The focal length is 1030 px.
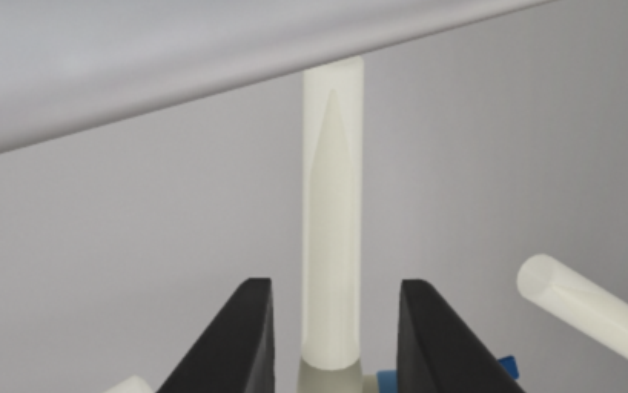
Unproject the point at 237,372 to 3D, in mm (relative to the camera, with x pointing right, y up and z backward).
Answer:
(-7, -15, -88)

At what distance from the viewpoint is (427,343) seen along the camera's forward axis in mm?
94

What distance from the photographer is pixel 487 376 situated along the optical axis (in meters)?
0.087

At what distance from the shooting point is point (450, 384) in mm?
85

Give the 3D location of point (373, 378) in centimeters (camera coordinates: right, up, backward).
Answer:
(0.7, -2.2, -12.3)

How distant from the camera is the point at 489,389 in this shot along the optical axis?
84 millimetres

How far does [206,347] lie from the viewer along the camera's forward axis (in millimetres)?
93

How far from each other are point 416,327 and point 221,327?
0.019m

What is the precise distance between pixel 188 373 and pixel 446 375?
0.071 feet

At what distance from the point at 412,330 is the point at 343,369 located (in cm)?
2.0

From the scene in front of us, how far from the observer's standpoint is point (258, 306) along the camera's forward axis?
10.4 cm

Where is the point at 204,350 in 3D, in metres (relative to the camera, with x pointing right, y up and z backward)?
(-0.010, -0.014, -0.092)

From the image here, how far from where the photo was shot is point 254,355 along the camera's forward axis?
0.092 metres

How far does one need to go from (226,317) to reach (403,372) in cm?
2.3

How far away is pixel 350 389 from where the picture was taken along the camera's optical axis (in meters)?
0.119

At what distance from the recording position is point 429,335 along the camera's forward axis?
0.096 meters
